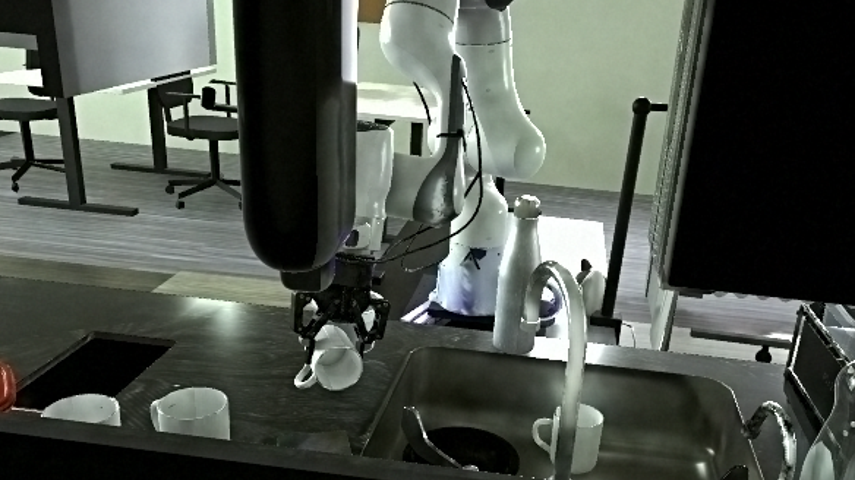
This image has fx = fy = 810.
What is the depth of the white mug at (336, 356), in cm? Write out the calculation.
Actual span ~ 8.2 cm
Endpoints: (322, 387), (347, 336)
Apparent span = sqrt((347 - 322)**2 + (387 - 336)**2) = 57 px
Distance from the camera = focal length * actual span / apparent span = 810 * 8.2 / 57 = 116.5 cm
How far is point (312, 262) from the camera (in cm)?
75.5
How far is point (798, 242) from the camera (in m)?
0.681
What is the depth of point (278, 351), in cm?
129.2
